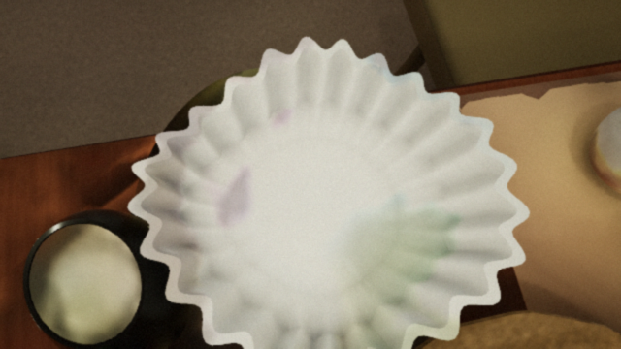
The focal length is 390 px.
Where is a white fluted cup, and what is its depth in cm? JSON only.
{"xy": [344, 252], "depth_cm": 17.8}
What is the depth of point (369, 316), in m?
0.164
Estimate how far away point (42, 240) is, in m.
0.153
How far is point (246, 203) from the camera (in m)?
0.182
